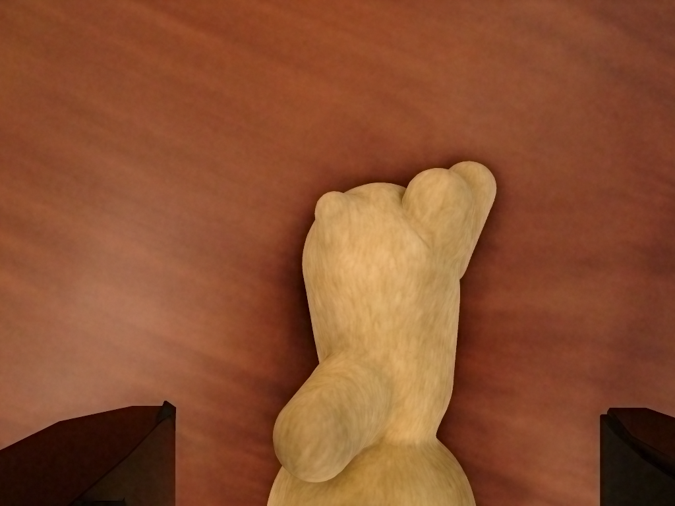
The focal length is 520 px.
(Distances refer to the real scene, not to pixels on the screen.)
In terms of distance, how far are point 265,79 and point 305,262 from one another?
35mm

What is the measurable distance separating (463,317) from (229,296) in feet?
0.141

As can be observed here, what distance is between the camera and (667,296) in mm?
95

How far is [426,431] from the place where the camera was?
0.078 meters

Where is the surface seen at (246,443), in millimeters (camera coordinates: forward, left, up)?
(98, 17, -36)

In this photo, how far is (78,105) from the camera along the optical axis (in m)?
0.091

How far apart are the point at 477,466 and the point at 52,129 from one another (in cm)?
9.9

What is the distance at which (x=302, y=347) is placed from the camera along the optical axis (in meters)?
0.096

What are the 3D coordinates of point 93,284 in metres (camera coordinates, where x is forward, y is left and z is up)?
(0.095, 0.044, -0.006)

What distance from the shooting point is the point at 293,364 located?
0.317 feet

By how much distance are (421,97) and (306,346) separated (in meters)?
0.049

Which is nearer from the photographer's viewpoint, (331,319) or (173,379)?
(331,319)

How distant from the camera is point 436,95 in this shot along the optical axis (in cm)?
9.1

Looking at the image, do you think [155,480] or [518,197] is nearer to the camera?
[155,480]

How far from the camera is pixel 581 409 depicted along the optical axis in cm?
9.8

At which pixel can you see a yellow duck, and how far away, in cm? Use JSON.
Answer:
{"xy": [377, 347], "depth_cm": 7.3}

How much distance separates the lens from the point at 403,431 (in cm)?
7.6
